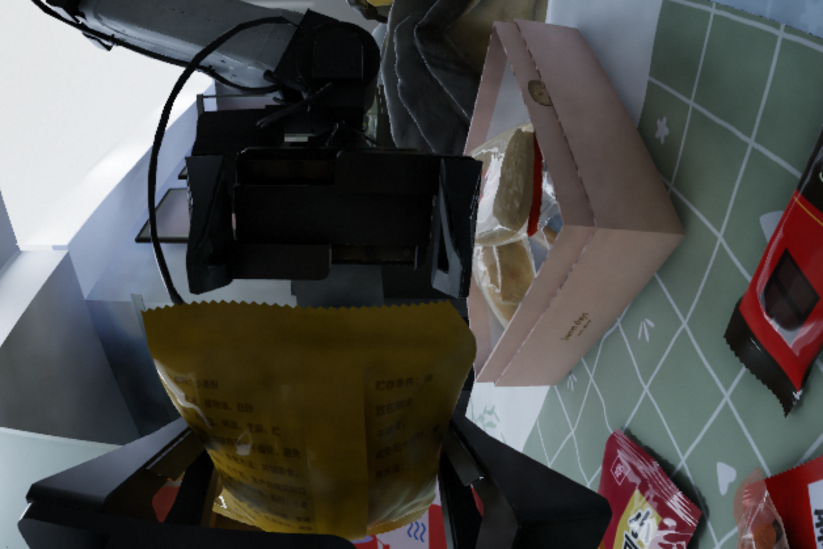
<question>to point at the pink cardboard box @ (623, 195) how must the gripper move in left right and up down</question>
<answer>right: 14.0 cm / up: 6.1 cm</answer>
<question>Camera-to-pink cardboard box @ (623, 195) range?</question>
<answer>approximately 22.6 cm</answer>
